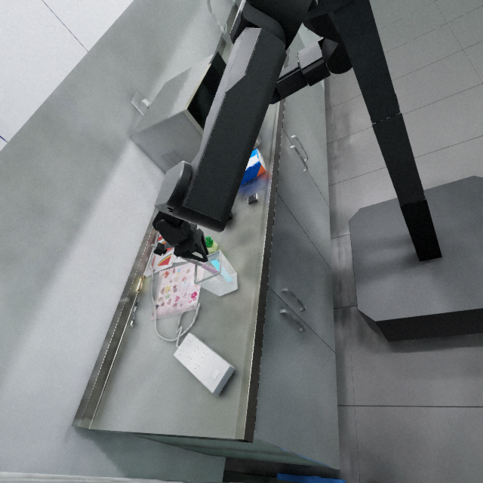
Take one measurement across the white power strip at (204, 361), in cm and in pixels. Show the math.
True span ≈ 8.2 cm
Opposite edges: (194, 375), (214, 350)
Apparent span = √((214 - 194)² + (375 - 350)²) = 32 px
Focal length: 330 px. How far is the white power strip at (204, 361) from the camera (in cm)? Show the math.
Distance from the camera = focal length · true span / apparent span = 330 · 8.2 / 32 = 84.6 cm
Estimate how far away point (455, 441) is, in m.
1.163
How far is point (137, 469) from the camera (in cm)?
117.1
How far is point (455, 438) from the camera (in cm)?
116.7
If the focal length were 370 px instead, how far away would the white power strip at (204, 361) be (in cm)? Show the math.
Distance from the camera = focal length · true span / apparent span = 370 · 8.2 / 32 = 94.8 cm
